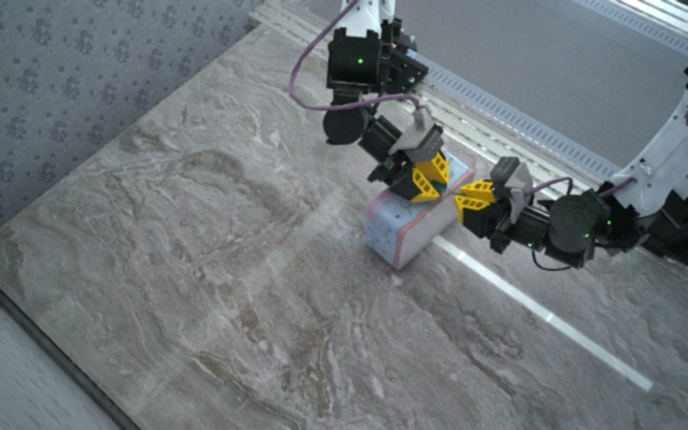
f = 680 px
Tell me how far into the scene pixel 359,416 sits, measured from the camera. (Unit: millimeters) Digits only. 985
Check which of pixel 443,425 and pixel 133,249 is farther from the camera. pixel 133,249
How far away does pixel 33,338 sit from the point where this was shot in millimeters? Digits only. 1902
Between pixel 235,153 and pixel 565,292, what's the distance in millimeters? Digits only. 622
Give the 3D distance separating pixel 33,338 and pixel 338,358. (Unit: millimeters) Digits only. 1228
Less than 2000 mm between the lens and pixel 338,358? yes
Less than 800 mm between the lens and pixel 235,153? no
